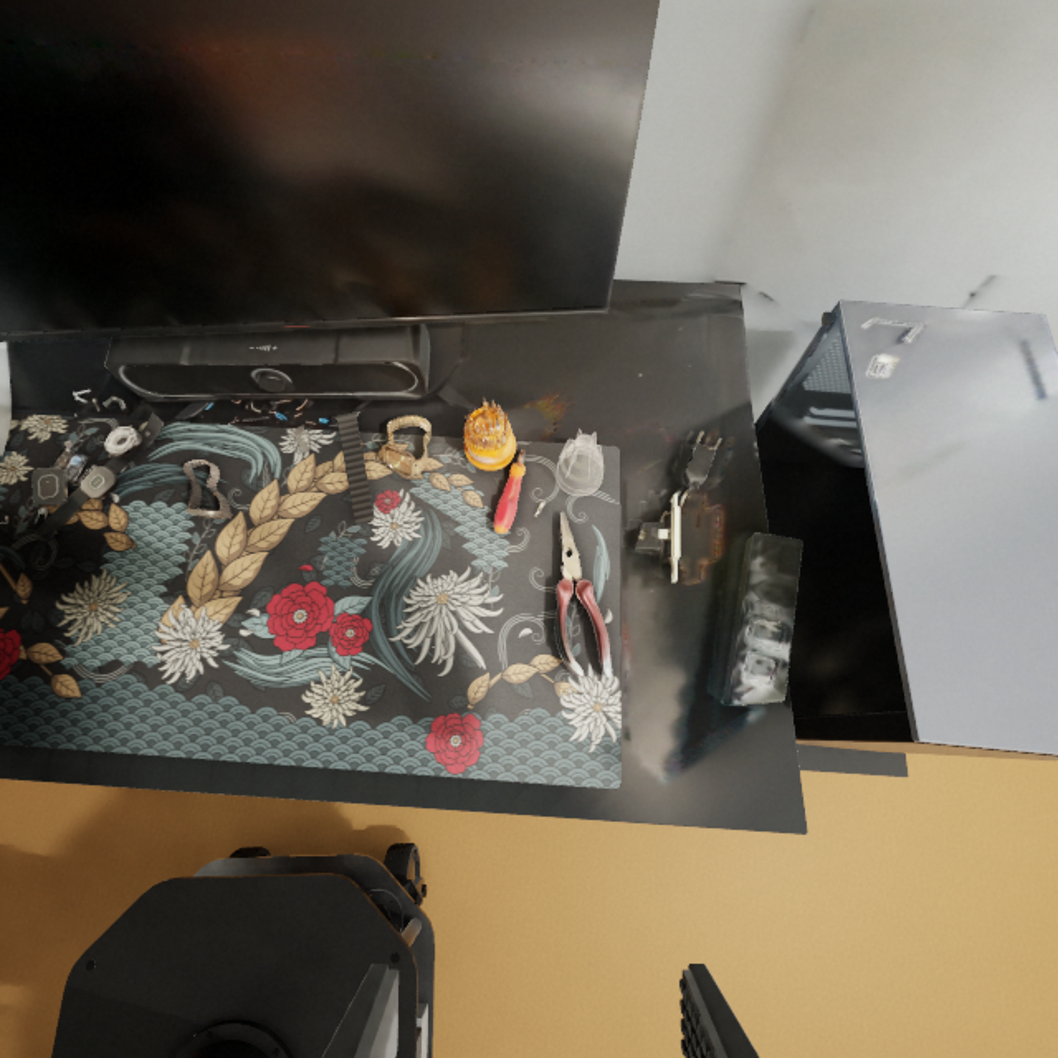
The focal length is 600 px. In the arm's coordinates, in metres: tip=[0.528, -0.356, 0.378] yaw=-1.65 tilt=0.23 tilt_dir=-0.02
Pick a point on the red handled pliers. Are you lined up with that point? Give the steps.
Red handled pliers: pixel (566, 589)
Going straight down, the gripper lands at: (537, 807)
Offset right in the picture ≈ 0.029 m
Offset up in the picture ≈ 0.197 m
Picture right, in the arm's axes = (cos(yaw), sin(yaw)) = (cos(-1.65), sin(-1.65)) = (-0.079, -0.997)
Picture up, in the arm's axes = (-sin(yaw), cos(yaw)) = (0.997, -0.079)
Move = offset right × picture right + offset up × picture up = 0.029 × (-0.079, -0.997) + 0.197 × (0.997, -0.079) = (0.194, -0.044) m
New position = tip + move = (0.528, -0.356) + (0.194, -0.044) = (0.722, -0.400) m
Distance to move = √(0.194² + (-0.044)²) = 0.199 m
Lined up (within 0.02 m)? 0.199 ≥ 0.02, so no
